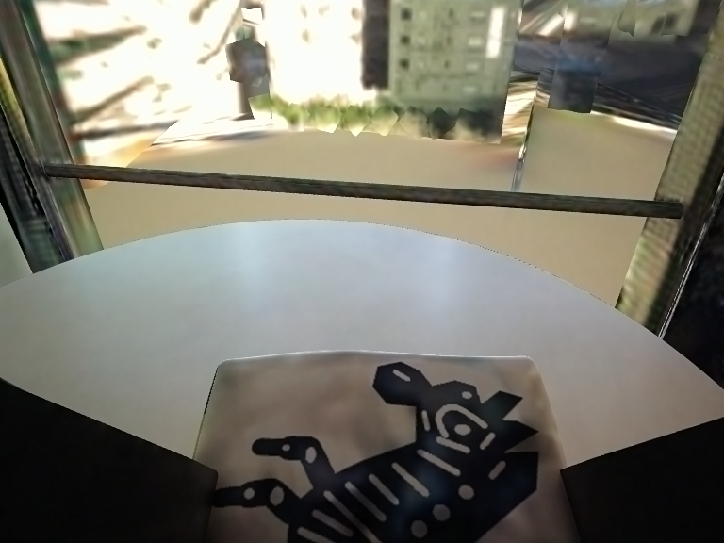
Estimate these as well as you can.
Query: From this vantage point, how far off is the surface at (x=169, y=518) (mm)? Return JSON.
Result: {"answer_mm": 77}
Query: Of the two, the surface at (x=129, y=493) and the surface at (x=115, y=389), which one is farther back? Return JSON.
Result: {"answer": "surface at (x=115, y=389)"}
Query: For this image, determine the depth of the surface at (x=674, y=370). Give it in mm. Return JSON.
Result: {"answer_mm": 525}
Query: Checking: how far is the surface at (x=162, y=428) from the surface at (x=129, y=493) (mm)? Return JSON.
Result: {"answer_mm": 446}
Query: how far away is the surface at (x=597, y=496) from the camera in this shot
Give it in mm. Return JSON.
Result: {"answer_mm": 84}
